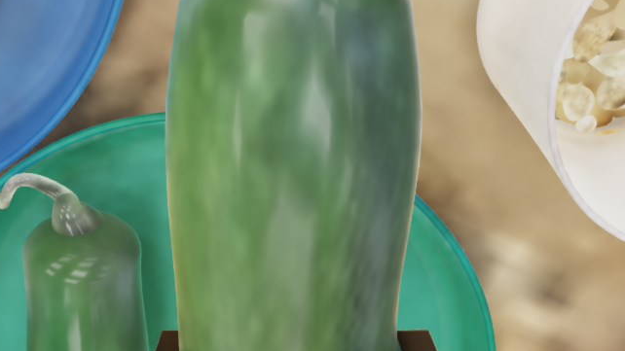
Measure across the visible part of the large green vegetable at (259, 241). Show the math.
True size: about 3.8 cm
Endpoints: (171, 241), (407, 241)
Apparent size = 407 - 171 = 236 px
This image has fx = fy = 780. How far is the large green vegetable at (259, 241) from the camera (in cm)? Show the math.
Distance = focal length * true size / apparent size = 780 * 3.8 / 236 = 12.6 cm
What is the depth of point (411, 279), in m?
0.258
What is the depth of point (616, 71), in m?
0.207
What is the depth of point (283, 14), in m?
0.105
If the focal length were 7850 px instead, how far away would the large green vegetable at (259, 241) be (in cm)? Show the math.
Distance = focal length * true size / apparent size = 7850 * 3.8 / 236 = 126.4 cm
